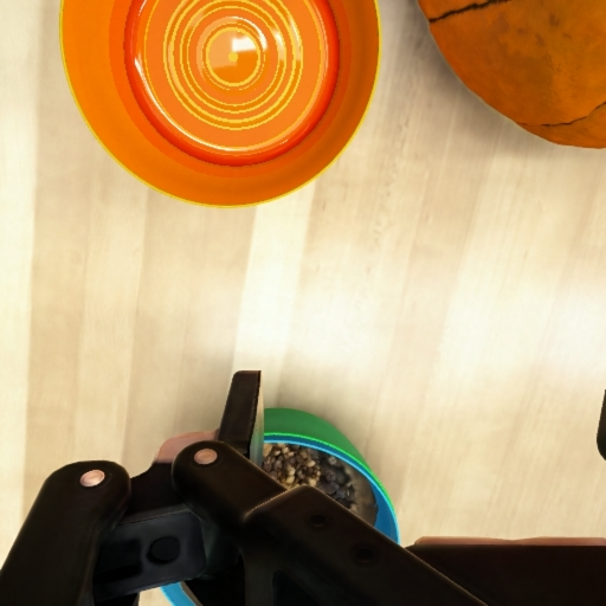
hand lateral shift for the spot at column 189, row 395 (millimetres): left: 93
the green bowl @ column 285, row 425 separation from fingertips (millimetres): 136
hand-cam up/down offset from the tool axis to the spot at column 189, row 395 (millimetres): down: 75
